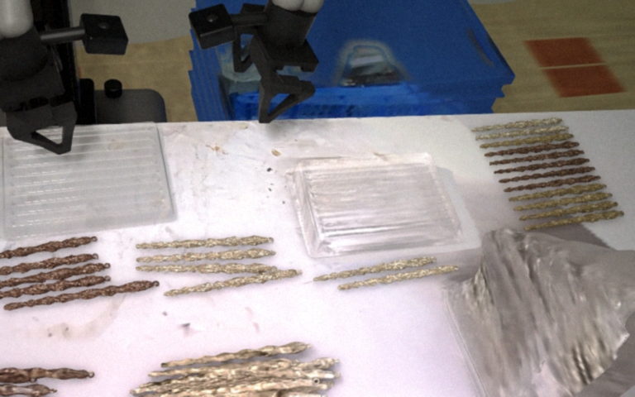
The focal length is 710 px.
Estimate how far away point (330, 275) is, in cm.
82.2
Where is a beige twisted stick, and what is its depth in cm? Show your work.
Location: (156, 246)
Edge pixels: (136, 245), (273, 239)
Size in pixels = sqrt((273 - 136)^2 + (245 - 239)^2) = 137 px
Actual size ≈ 15.8 cm
Distance = focal length * actual size / size in pixels = 710 * 15.8 / 137 = 81.9 cm
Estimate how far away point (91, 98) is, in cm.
151.8
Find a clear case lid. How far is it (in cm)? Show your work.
Location: (382, 204)
Edge pixels: (296, 210), (448, 194)
Size in pixels = sqrt((448 - 296)^2 + (210 - 194)^2) = 153 px
Actual size ≈ 19.6 cm
Distance = focal length * actual size / size in pixels = 710 * 19.6 / 153 = 91.0 cm
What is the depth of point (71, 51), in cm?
135.0
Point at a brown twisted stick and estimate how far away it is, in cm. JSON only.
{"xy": [567, 181], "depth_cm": 98.6}
